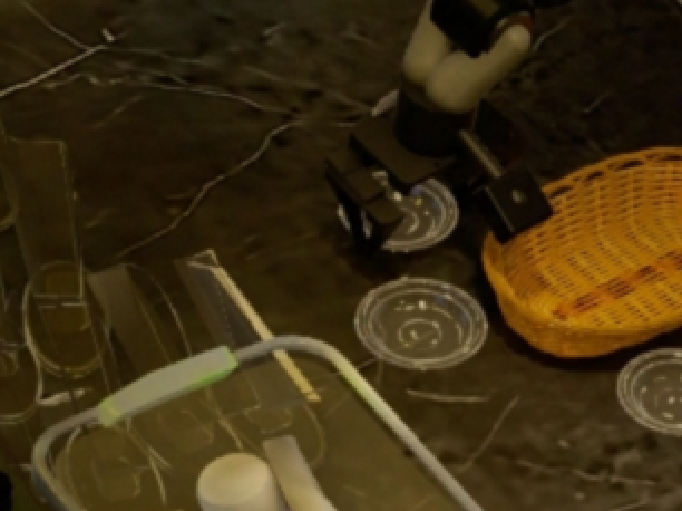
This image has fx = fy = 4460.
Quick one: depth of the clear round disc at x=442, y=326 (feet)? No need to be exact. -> 10 ft
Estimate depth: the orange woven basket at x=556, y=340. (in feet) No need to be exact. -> 10 ft
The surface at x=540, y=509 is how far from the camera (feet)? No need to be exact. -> 10 ft
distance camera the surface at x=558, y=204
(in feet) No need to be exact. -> 11 ft
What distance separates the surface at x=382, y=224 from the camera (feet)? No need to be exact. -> 10 ft
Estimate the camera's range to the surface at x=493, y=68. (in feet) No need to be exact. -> 10 ft
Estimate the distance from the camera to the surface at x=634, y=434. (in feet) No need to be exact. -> 10 ft
